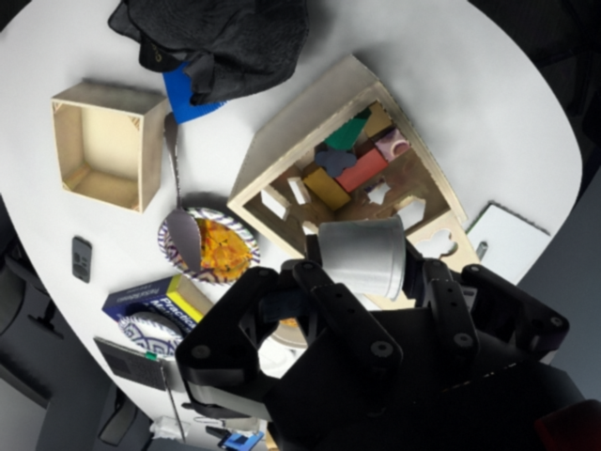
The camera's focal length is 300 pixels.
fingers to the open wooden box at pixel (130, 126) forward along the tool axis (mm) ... 181
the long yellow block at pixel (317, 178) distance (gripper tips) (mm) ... 165
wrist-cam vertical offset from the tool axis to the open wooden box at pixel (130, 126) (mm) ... 78 up
